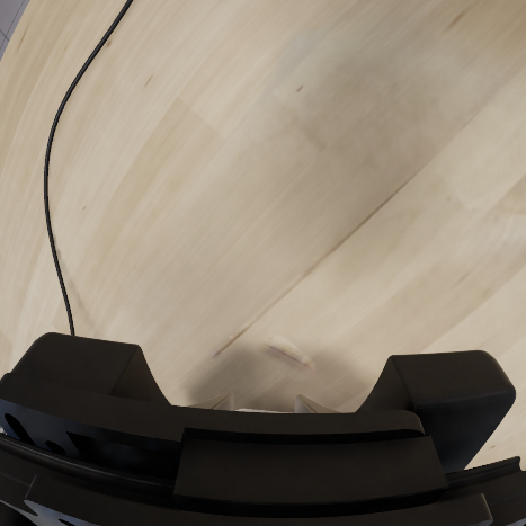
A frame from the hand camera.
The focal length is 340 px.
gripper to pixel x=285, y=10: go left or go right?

right

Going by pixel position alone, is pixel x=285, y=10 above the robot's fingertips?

yes

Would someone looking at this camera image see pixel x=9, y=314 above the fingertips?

yes

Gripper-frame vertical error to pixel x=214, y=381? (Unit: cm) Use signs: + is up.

-7.2

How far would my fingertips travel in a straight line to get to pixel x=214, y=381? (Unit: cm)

11.4

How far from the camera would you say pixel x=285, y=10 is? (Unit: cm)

15.5

